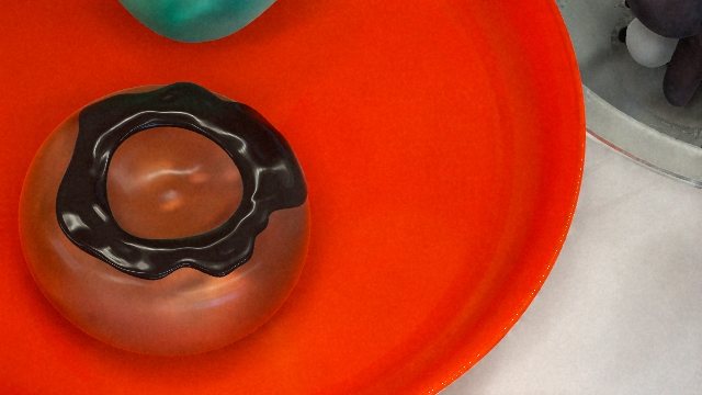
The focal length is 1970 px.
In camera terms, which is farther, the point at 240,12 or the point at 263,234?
the point at 240,12

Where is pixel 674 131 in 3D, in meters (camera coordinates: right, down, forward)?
(0.093, -0.019, 0.565)

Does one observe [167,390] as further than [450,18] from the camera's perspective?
No

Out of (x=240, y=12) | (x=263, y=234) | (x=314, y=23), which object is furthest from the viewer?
(x=314, y=23)

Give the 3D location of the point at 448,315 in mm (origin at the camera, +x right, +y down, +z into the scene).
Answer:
(21, 26, 433)

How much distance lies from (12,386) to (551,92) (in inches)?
5.56

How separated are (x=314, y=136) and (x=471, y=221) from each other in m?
0.041

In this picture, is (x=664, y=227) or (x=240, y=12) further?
(x=664, y=227)

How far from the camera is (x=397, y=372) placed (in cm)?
42.3

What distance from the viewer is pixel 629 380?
462 mm

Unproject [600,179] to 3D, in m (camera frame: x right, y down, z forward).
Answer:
(0.062, -0.004, 0.491)

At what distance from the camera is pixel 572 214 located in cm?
42.9

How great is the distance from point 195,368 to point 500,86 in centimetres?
10.5

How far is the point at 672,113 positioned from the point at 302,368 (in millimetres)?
191

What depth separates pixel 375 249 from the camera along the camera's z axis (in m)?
0.439

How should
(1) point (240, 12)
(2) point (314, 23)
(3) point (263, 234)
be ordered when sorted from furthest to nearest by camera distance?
(2) point (314, 23)
(1) point (240, 12)
(3) point (263, 234)

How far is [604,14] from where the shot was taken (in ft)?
1.916

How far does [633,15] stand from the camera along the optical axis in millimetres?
587

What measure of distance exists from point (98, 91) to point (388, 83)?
0.223ft

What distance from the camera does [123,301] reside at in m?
0.399

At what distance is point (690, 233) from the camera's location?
0.486m

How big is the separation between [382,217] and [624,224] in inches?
2.88

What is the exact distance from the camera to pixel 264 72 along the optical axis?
0.459 meters
